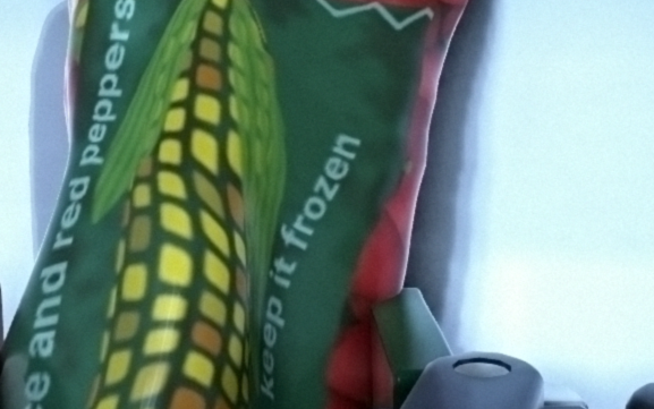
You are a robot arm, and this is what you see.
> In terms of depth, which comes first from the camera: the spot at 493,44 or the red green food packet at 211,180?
For the spot at 493,44 versus the red green food packet at 211,180, closer to the camera is the red green food packet at 211,180.
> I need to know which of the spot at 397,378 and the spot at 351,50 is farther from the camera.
Comparing the spot at 397,378 with the spot at 351,50, the object at greater depth is the spot at 351,50.
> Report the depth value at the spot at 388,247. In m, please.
The distance between the lens and the spot at 388,247 is 0.165 meters.
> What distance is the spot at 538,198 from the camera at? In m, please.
From the viewpoint of this photo, the spot at 538,198 is 0.186 meters away.
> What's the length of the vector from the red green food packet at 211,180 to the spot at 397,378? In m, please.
Measured in 3D, the distance from the red green food packet at 211,180 to the spot at 397,378 is 0.033 meters.
